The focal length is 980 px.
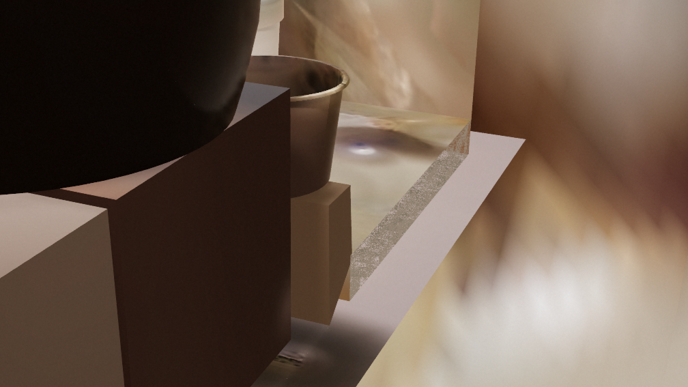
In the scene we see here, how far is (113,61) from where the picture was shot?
1019 mm

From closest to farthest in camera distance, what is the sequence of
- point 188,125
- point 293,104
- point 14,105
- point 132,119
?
point 14,105, point 132,119, point 188,125, point 293,104

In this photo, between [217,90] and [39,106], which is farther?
[217,90]

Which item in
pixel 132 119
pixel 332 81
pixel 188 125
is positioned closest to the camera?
pixel 132 119

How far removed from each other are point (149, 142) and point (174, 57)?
0.10 meters

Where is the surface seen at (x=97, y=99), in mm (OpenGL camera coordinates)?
(-261, 99, -1031)

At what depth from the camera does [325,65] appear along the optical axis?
176.2 centimetres

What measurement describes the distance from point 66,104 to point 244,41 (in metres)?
0.26

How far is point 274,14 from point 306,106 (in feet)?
1.63

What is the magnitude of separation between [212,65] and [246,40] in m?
0.09

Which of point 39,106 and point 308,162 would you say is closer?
point 39,106

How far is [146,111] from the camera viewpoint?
108.1 centimetres

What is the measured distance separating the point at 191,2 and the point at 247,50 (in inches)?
6.85

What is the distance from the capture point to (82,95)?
1.02 meters

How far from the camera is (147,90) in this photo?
3.495 ft

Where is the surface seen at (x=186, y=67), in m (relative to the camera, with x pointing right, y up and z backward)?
(-0.176, 0.141, -1.094)

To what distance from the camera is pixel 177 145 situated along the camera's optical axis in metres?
1.15

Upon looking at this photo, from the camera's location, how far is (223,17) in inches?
44.21

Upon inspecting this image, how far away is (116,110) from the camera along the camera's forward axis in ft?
3.45

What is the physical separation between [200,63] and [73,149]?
173 mm

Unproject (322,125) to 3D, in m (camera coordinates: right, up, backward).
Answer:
(-0.036, 0.113, -1.620)

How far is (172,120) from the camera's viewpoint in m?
1.12

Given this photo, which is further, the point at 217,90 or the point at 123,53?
the point at 217,90
